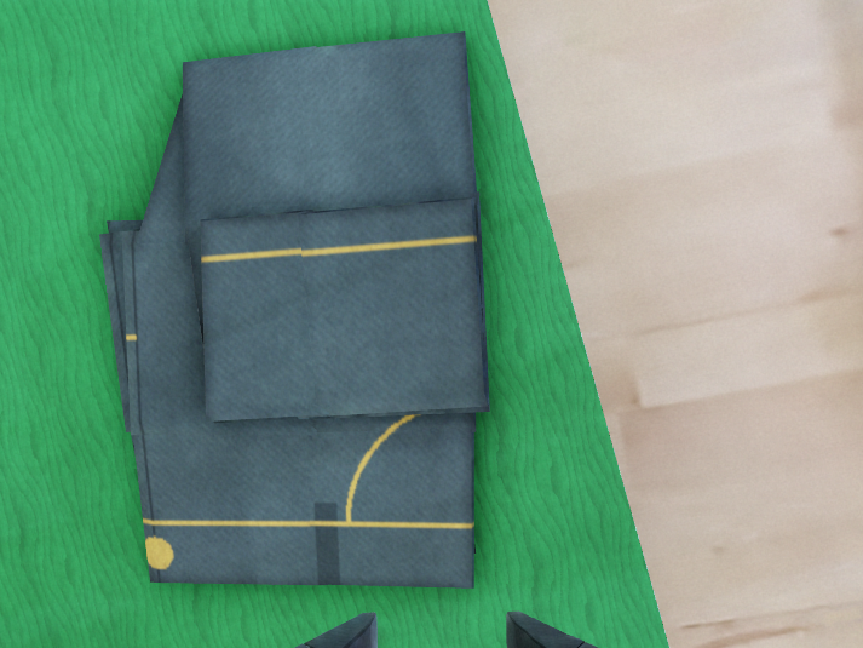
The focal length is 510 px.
1. how far r the fingers from the denim trousers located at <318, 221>
No need to be exact. Use a full sentence.
Measured from the fingertips, the denim trousers are 15 cm away.
2. Should the end effector go left or right so it's aligned with pixel <807, 87>? Tell me briefly.
To center on pixel <807, 87>, the arm must translate right.
3. In the wrist-mounted camera's picture, how far above or below the tool's aim does pixel <297, 239> appear? No need to be exact. Use a full sentence.
In the tool frame, the up-or-down offset from the tool line to pixel <297, 239> is 12 cm up.
4. Pixel <426, 230> — depth? No need to be exact. Tell me briefly.
Pixel <426, 230> sits 20 cm from the camera.
5. Can you see if pixel <297, 239> is left of the fingertips? Return a boolean.
True
6. How much higher or lower than the tool line is pixel <426, 230>, as seen by the wrist camera? No need to be exact. Use a full sentence.
In the wrist view, the vertical jog that puts the tool tip in line with pixel <426, 230> is 12 cm up.
7. In gripper-forward terms, how far away is pixel <807, 87> from the tips? No need to be exact. Use a full sentence.
Moving straight along its axis, the tool tip reaches the level of pixel <807, 87> after 17 cm.
8. how far do the fingers have to go forward to get to pixel <297, 239>
No need to be exact. Use a full sentence.
Looking down the gripper's axis, the fingertips are behind pixel <297, 239> by 6 cm.
